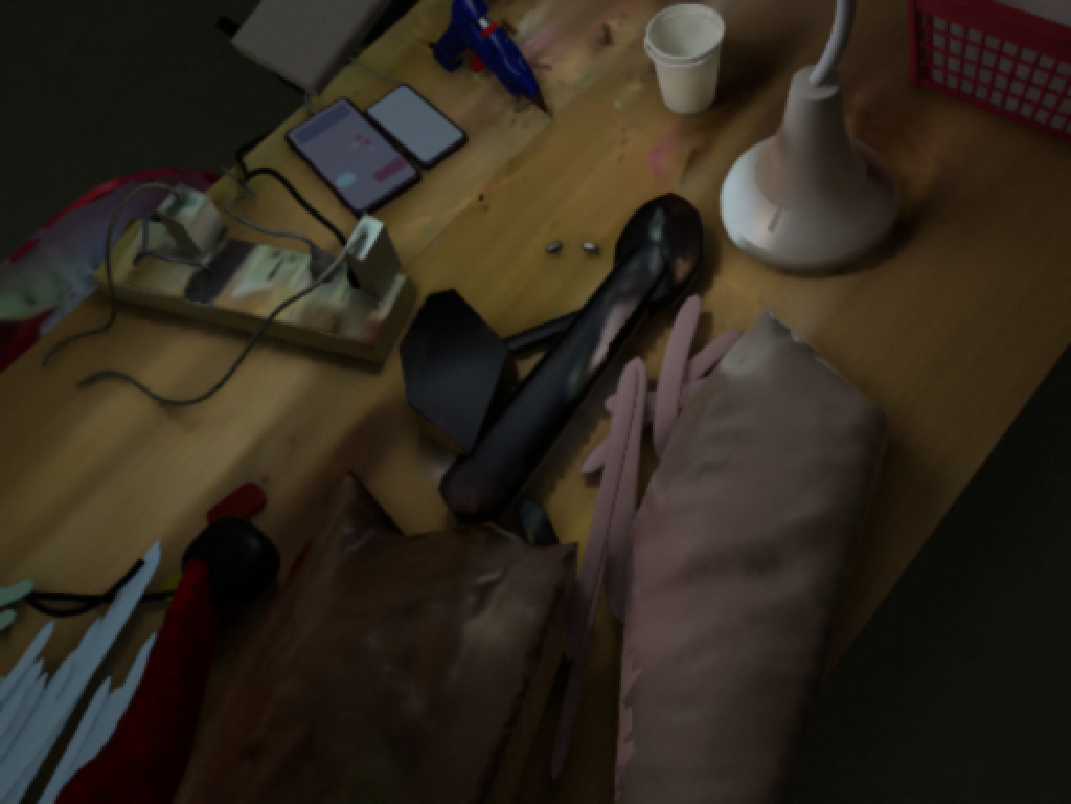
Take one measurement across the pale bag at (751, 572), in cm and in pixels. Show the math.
Real size ≈ 15.7 cm
Endpoints: (627, 537), (842, 598)
Size in the image = √((842 - 627)² + (598 - 537)²) = 223 px
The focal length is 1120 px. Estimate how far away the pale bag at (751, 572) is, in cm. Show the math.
Distance = focal length × real size / size in the image = 1120 × 15.7 / 223 = 78.9 cm
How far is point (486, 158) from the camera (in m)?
1.102
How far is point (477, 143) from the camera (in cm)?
111.3
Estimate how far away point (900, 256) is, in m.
0.965
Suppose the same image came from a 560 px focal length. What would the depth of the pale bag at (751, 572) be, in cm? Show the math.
Distance = focal length × real size / size in the image = 560 × 15.7 / 223 = 39.4 cm
